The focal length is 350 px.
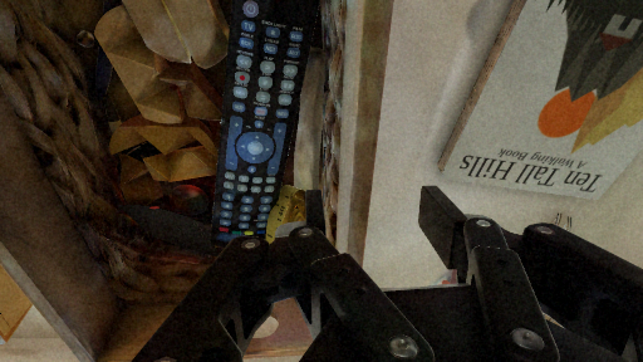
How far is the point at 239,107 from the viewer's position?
0.223 m

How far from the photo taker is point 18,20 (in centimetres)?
18.2

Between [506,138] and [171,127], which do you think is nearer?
[171,127]

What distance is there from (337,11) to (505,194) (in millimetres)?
252

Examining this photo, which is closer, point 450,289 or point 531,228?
point 450,289

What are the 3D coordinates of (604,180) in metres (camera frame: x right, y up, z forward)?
(0.252, 0.001, 0.311)

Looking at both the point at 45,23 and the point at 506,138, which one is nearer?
the point at 45,23

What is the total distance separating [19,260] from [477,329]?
22.1 centimetres

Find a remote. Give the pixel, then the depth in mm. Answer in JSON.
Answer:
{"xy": [265, 45], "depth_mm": 204}

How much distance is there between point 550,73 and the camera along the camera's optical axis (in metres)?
0.248

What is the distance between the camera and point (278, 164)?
0.828 ft

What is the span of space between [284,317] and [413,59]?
21.7 cm

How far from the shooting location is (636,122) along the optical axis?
0.277 m

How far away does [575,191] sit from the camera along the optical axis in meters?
0.317

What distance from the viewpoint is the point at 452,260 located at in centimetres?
13.6

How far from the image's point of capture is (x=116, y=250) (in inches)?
10.55

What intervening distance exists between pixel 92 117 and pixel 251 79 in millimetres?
120

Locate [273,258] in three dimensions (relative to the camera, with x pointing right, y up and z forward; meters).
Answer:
(-0.016, -0.026, 0.115)
